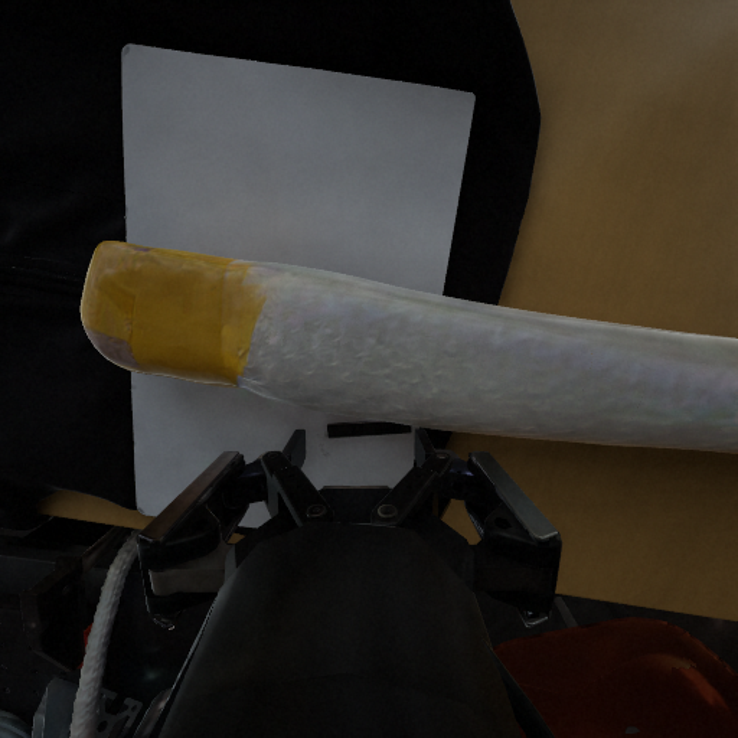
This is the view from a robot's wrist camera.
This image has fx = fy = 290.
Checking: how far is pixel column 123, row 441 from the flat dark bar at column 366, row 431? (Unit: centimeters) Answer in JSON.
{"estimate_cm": 17.7}
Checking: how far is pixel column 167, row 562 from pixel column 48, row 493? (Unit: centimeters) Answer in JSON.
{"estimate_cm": 23.3}
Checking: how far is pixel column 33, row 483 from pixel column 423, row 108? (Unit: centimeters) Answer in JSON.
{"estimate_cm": 36.6}
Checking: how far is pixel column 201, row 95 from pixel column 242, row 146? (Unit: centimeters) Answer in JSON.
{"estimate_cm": 3.3}
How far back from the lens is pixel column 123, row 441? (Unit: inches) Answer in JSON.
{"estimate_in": 8.3}
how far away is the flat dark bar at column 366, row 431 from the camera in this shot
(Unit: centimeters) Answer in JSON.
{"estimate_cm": 20.2}
